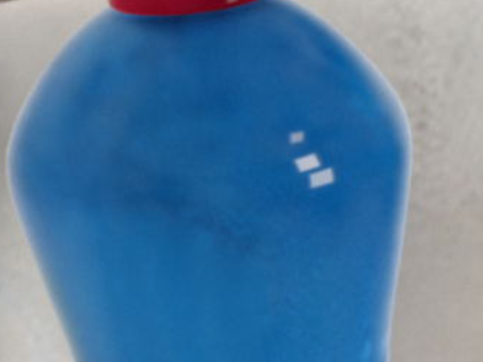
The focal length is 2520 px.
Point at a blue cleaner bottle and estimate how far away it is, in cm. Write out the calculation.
Pixel: (173, 156)
Edge pixels: (7, 175), (410, 175)
Size in pixels = 410 − 7 = 403 px
Actual size ≈ 6.7 cm
Distance from the camera = focal length × actual size / size in pixels = 2520 × 6.7 / 403 = 41.9 cm
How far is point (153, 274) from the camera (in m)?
0.404
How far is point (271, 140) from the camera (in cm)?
40.0
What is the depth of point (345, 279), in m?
0.411
